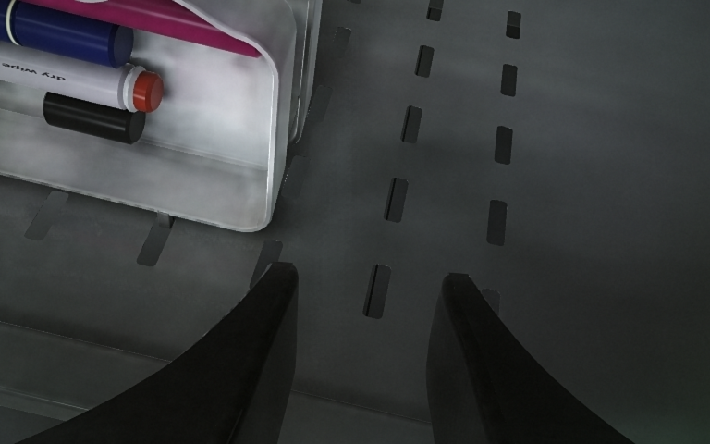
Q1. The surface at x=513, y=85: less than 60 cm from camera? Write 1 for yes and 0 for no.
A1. 0

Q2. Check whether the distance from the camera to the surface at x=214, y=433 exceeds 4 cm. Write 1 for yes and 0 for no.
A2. 1

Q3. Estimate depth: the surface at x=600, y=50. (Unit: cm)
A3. ~30.1 cm

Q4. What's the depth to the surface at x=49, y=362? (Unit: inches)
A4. ~7.0 in

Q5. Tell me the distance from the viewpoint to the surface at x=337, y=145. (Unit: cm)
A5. ~24.9 cm

